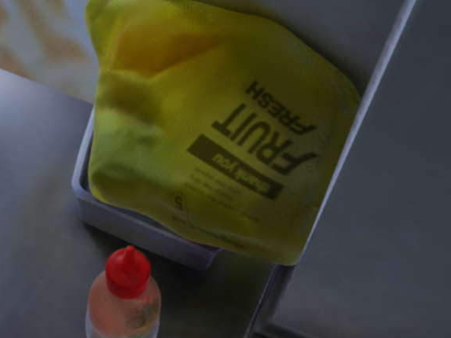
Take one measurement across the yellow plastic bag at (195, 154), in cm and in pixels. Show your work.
Real size ≈ 17.3 cm
Opposite edges: (174, 232), (234, 11)
Size in the image = sqrt((234 - 174)^2 + (232 - 11)^2) = 229 px
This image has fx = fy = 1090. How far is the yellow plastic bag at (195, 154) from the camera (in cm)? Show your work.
Depth = focal length * real size / size in the image = 1090 * 17.3 / 229 = 82.3 cm
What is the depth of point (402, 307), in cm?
76.9
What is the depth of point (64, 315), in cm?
90.3
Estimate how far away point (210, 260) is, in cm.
90.5
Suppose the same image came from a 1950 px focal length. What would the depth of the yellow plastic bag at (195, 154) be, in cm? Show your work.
Depth = focal length * real size / size in the image = 1950 * 17.3 / 229 = 147.3 cm
